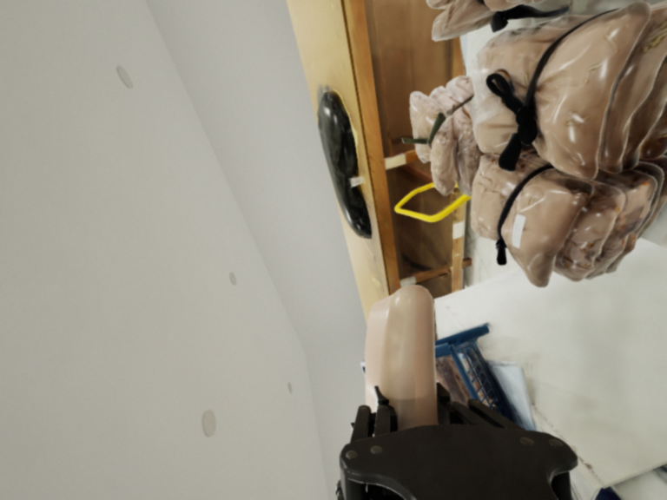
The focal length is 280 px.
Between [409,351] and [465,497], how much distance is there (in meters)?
0.076

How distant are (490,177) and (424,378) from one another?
0.325m

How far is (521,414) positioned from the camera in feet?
1.930

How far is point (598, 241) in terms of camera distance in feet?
0.984

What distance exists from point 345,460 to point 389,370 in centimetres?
6.6

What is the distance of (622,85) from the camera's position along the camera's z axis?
0.778 feet

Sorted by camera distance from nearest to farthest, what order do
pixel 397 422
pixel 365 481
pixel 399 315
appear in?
pixel 365 481 → pixel 397 422 → pixel 399 315

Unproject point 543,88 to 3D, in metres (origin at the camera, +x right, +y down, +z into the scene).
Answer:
(0.212, -0.163, 0.280)

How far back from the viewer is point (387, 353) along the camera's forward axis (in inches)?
6.61

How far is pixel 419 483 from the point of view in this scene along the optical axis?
92mm

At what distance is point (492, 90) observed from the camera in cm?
31.4

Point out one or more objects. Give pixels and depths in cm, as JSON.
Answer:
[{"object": "flat white sheet", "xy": [509, 385], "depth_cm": 60.6}, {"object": "blue crate", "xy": [452, 342], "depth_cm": 68.3}]

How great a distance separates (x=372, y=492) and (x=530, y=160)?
1.347 ft

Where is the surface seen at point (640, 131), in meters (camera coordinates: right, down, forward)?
(0.291, -0.112, 0.262)

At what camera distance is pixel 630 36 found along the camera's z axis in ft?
0.703

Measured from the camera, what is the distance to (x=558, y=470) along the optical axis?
0.098 metres

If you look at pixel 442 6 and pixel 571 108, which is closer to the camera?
pixel 571 108

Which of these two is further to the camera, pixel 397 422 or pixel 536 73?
pixel 536 73
